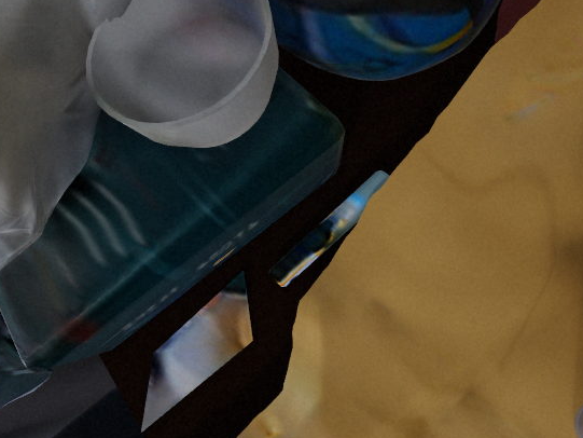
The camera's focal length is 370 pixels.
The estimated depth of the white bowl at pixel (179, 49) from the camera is 23 cm.
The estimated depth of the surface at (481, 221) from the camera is 25 cm.
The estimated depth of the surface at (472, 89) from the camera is 24 cm.
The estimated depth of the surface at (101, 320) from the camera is 23 cm.
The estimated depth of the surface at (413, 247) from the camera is 25 cm.
